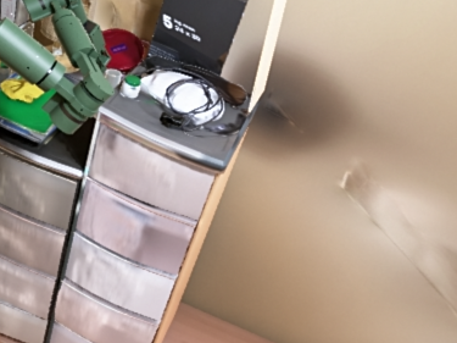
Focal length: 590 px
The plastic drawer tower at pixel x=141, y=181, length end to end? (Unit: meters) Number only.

0.34

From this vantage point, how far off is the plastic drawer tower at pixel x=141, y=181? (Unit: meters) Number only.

1.62

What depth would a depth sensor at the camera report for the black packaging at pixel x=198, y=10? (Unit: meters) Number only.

1.72

